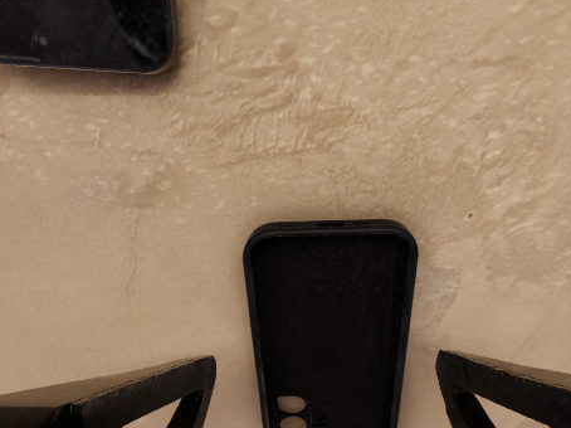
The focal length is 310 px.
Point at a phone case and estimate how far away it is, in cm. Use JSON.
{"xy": [351, 377], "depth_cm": 17.3}
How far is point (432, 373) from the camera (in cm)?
17.7
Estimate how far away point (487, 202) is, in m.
0.137
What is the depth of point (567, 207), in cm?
13.8
